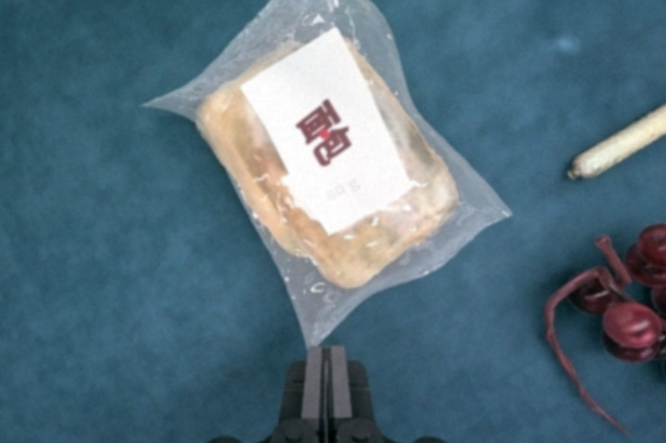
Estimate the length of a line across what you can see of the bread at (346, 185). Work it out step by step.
Physical size ≈ 13.1 cm
Endpoints: (241, 32), (411, 279)
Size in the image = √((411 − 241)² + (279 − 32)²) = 300 px
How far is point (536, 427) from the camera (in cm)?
20.3
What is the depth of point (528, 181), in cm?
20.6
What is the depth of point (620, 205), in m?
0.206
